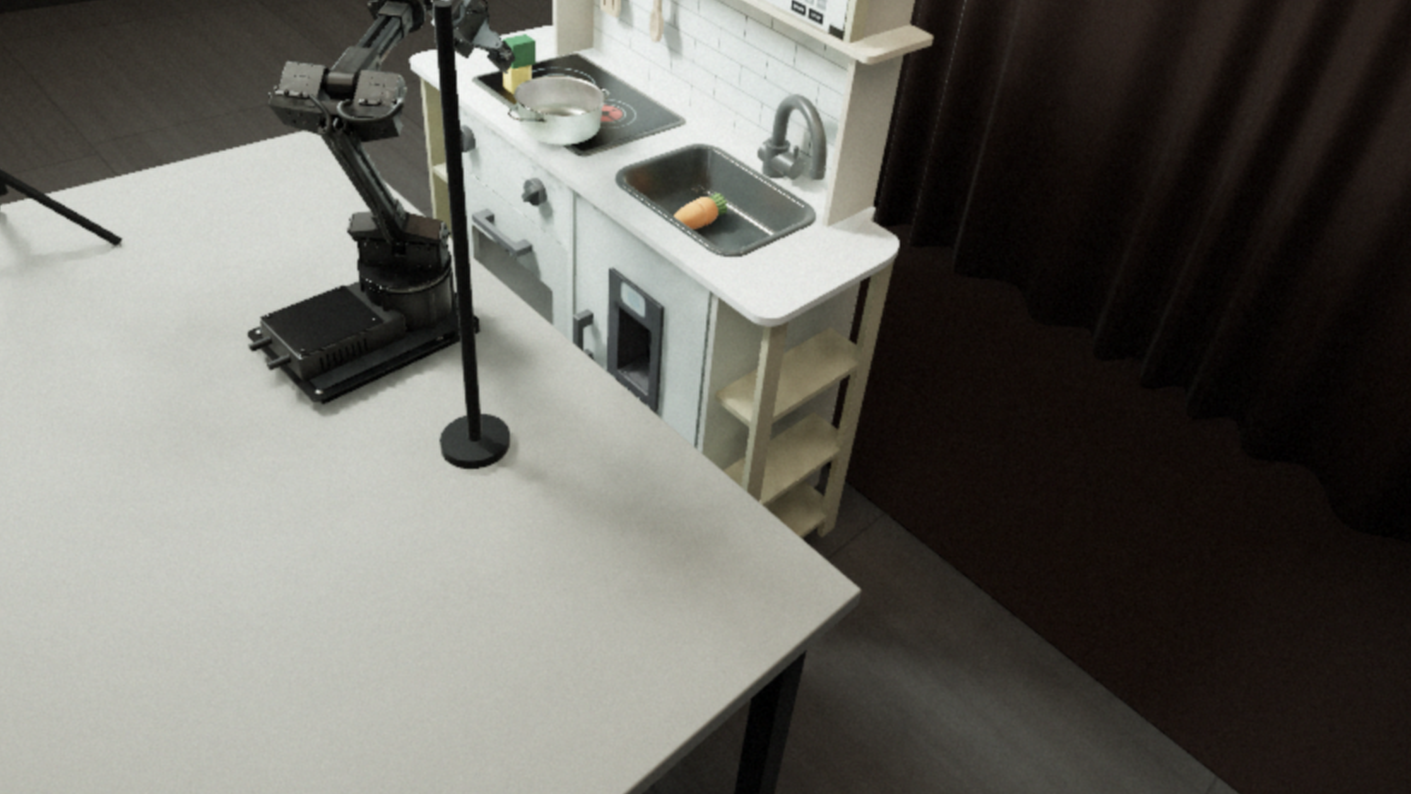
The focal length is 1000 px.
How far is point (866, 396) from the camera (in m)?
1.865
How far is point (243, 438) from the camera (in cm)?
102.1
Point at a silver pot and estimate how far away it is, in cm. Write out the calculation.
Location: (558, 103)
Opposite edges: (515, 97), (599, 120)
Span in pixels = √((599 - 515)² + (120 - 97)²) = 87 px
Real span ≈ 12.0 cm
Distance = focal length × real span / span in pixels = 1000 × 12.0 / 87 = 137.9 cm
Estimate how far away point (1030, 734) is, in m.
1.365
